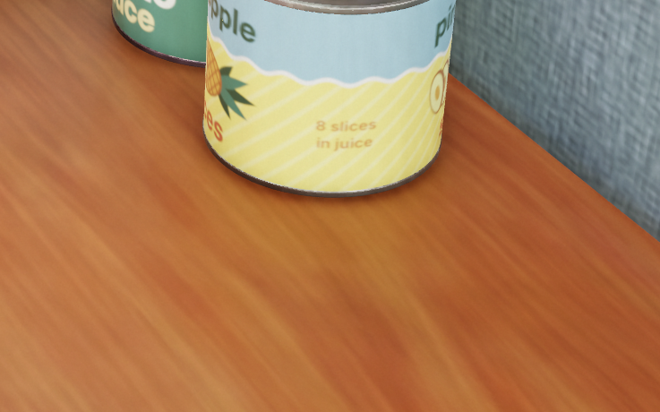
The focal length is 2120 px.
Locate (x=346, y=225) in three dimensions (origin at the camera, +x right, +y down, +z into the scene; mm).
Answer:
(4, 5, 548)

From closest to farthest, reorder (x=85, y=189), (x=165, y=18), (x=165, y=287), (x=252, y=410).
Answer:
(x=252, y=410)
(x=165, y=287)
(x=85, y=189)
(x=165, y=18)

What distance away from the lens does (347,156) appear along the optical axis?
552 mm

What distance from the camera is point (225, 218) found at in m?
0.547

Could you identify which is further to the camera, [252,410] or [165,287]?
[165,287]

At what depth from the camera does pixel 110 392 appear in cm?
48.4

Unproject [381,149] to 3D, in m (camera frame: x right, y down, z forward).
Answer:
(0.014, -0.015, 0.554)

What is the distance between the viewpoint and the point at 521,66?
0.586 m

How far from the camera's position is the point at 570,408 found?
0.490m

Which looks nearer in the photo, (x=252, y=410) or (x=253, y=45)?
(x=252, y=410)

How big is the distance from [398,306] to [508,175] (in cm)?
7.0

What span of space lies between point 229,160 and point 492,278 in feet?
0.266

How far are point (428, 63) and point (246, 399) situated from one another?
4.46 inches

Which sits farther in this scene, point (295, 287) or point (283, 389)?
point (295, 287)

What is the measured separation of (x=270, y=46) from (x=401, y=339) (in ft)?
0.277

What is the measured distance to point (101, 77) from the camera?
0.603m

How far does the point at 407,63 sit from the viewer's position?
1.783 feet

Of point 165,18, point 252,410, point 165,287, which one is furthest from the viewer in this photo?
point 165,18

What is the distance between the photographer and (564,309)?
52.3 cm

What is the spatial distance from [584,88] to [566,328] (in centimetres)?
7.8

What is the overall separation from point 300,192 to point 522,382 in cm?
9.2

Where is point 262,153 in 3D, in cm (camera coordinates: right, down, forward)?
(-1.8, -1.4, 55.6)

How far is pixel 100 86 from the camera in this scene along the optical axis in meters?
0.599
